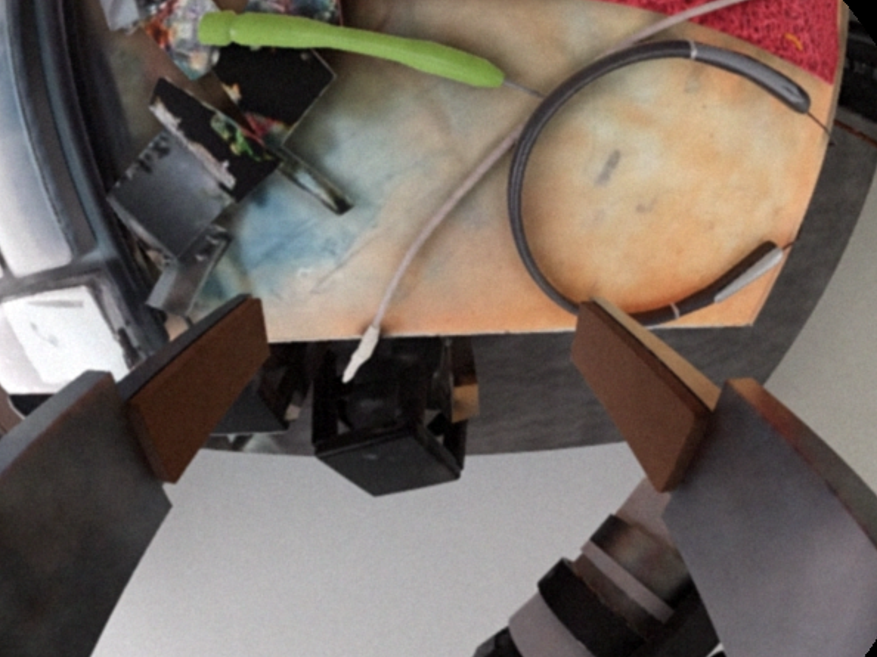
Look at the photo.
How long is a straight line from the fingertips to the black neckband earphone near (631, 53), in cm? 13.0 cm away.
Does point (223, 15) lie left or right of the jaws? My answer: left.
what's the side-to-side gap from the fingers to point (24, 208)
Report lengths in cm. 19.7 cm left, roughly.
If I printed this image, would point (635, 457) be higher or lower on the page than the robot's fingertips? In the image, point (635, 457) appears lower than the robot's fingertips.
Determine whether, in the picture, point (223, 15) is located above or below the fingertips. Point (223, 15) appears above the fingertips in the picture.
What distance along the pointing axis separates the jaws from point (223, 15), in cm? Point (223, 15): 4.1 cm.
